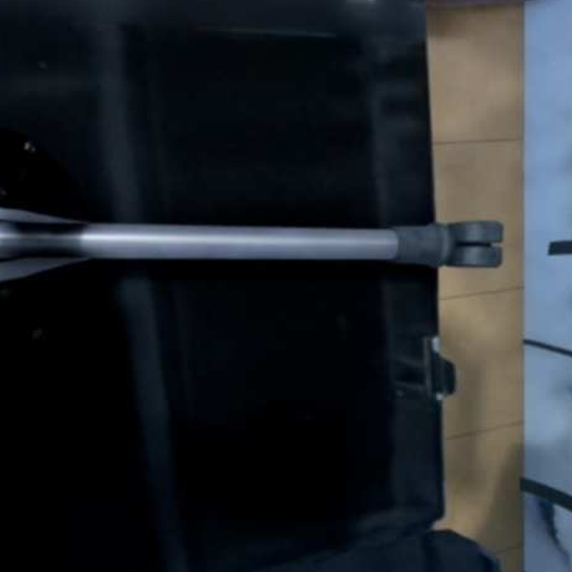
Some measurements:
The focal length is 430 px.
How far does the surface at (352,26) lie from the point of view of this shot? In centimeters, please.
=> 21 cm
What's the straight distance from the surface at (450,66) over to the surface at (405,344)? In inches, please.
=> 31 in
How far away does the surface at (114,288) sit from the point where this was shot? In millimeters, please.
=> 192 mm
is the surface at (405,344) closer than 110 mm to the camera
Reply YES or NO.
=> NO
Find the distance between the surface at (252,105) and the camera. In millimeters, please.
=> 201 mm
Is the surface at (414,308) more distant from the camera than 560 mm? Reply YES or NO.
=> NO
